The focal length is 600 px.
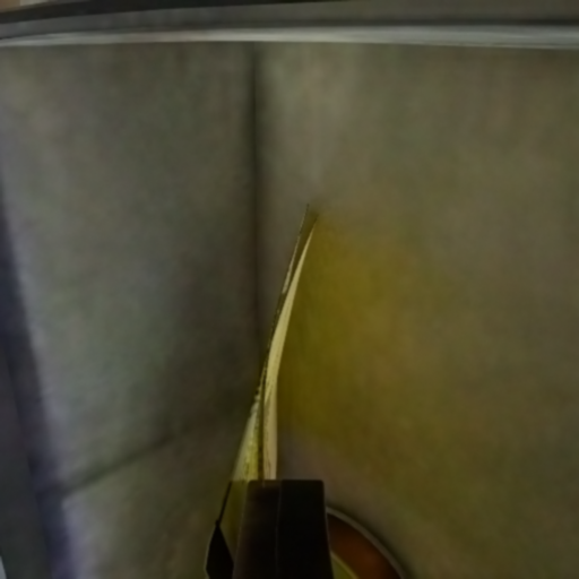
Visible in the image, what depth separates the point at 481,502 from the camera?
0.192 m

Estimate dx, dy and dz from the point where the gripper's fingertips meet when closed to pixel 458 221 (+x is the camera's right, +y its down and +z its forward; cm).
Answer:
(4.8, -5.9, 7.1)

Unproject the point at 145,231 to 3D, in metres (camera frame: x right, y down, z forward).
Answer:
(-0.048, -0.019, 0.199)

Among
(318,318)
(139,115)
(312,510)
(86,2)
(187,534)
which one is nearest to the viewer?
(86,2)

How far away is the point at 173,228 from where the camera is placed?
0.207 meters

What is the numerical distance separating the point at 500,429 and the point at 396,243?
0.209 feet

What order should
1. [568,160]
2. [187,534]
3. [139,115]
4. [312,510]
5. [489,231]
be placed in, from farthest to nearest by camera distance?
[187,534] > [139,115] > [489,231] > [568,160] > [312,510]

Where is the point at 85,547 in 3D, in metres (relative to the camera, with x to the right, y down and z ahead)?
(-0.076, 0.096, 0.222)

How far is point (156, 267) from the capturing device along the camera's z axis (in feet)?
0.678

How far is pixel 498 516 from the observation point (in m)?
0.188

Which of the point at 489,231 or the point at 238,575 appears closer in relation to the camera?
the point at 238,575

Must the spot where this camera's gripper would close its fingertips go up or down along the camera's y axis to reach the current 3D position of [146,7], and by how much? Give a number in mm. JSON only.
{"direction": "up", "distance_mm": 66}

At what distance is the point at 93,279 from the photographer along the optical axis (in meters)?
0.191

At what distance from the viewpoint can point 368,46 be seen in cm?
17.4

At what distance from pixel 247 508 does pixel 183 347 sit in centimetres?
14.5

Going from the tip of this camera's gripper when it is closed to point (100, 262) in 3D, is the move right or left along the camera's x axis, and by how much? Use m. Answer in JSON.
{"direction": "left", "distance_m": 0.060}

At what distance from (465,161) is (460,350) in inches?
2.22

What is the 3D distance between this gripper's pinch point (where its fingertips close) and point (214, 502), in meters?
0.181

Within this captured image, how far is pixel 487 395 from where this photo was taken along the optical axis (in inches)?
7.01

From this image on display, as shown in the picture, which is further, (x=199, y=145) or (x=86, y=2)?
(x=199, y=145)

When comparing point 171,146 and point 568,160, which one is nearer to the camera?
point 568,160

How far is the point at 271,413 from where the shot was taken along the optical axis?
220mm

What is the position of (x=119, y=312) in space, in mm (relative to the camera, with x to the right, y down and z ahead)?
(-57, 8, 202)

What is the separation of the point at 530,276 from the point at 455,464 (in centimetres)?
7.1

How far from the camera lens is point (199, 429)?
246 millimetres

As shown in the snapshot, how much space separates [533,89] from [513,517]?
0.125 meters

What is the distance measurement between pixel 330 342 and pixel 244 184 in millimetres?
67
